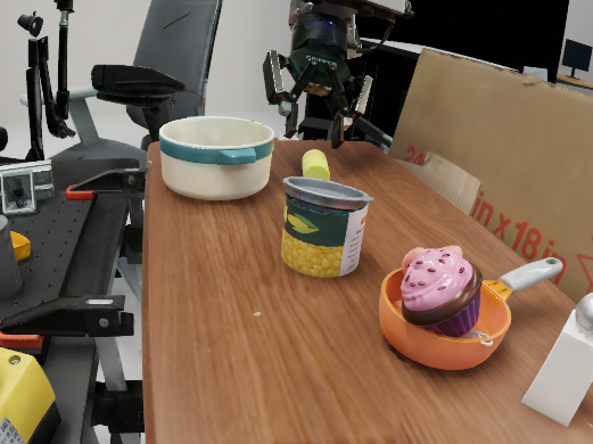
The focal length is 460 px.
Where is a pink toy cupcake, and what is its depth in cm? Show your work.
Location: (439, 280)
Edge pixels: (433, 332), (451, 251)
Size in pixels = √((451 − 433)² + (332 − 251)²) = 83 px
Actual size ≈ 4.6 cm
Distance from the camera = focal length × actual size / size in pixels = 460 × 4.6 / 83 = 25.5 cm
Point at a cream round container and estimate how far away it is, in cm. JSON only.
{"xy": [229, 142], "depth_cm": 55.1}
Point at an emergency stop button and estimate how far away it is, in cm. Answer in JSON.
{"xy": [2, 410], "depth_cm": 19.1}
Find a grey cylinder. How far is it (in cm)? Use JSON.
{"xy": [2, 277], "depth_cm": 32.8}
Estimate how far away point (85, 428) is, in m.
0.26
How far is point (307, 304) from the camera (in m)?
0.32
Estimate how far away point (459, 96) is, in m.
0.57
